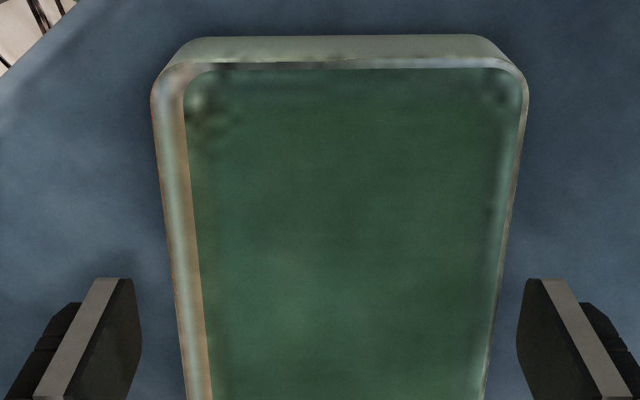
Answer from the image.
point (237, 43) distance along gripper axis (centimeters) = 1
EE vertical move in image to aim at point (195, 48) = up
point (492, 45) offset above or below gripper aim (wrist camera) (centimeters; use signs: + is up) = +6
point (492, 45) camera range (centimeters) = 13
required lateral move for point (237, 43) = left
Cam-frame TCP up/down to face point (237, 43) = up
